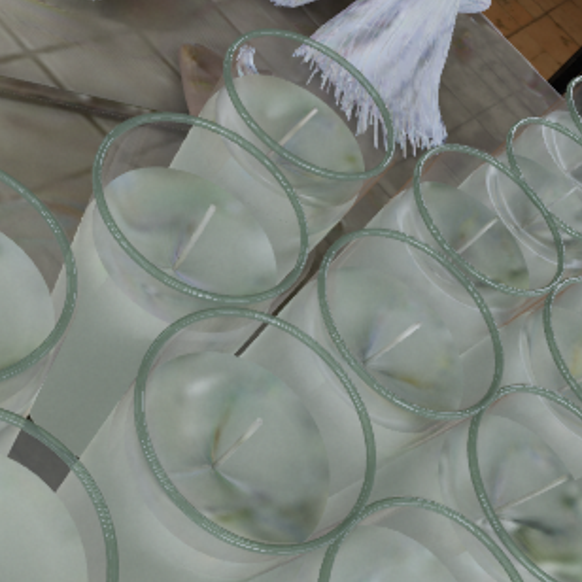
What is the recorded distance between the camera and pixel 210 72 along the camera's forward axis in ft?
1.717

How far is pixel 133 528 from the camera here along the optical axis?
0.656ft

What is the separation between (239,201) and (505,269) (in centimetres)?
13.9

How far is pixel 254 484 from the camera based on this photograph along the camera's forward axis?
0.753ft

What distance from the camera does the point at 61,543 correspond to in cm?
17.4

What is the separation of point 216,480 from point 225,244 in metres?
0.096

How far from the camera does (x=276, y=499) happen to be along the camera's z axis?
22.6cm

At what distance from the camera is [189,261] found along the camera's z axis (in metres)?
0.274

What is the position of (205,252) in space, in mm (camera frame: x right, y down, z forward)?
(-34, -14, 277)

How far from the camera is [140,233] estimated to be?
264mm

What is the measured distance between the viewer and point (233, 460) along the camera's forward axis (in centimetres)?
23.3

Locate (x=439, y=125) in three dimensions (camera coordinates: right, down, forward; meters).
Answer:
(0.111, -0.125, 0.622)

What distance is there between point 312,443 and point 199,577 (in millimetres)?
61

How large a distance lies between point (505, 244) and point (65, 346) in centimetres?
21.3

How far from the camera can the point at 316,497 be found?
228 mm

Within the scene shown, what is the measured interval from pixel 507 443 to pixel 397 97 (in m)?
0.371

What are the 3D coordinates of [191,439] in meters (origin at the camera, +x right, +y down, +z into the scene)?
(-0.033, 0.049, 0.228)
